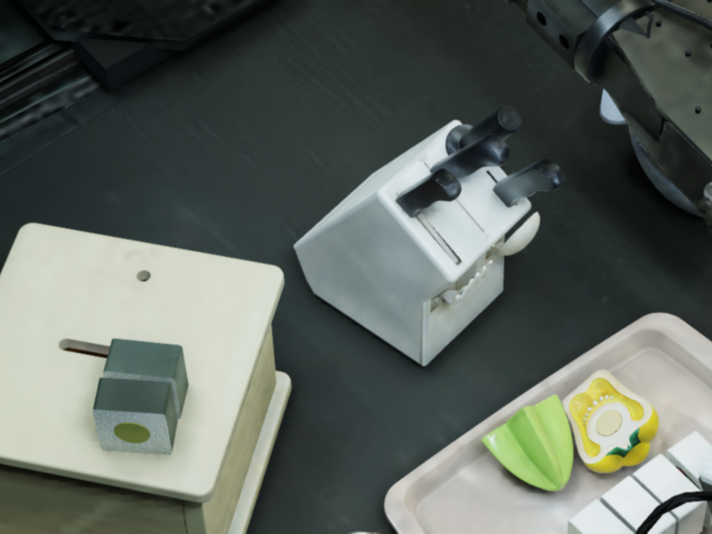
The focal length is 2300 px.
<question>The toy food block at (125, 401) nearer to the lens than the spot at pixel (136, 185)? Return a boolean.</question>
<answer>true</answer>
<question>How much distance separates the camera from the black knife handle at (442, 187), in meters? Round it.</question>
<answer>1.2m</answer>
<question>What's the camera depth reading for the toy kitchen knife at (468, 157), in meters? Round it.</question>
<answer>1.2m</answer>
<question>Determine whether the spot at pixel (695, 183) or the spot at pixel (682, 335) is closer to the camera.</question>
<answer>the spot at pixel (695, 183)</answer>
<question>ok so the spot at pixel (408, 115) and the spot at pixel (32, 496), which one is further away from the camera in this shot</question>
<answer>the spot at pixel (408, 115)</answer>
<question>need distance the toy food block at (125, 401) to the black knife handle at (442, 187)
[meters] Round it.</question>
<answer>0.2m</answer>
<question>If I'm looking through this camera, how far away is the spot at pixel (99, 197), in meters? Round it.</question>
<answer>1.4m</answer>
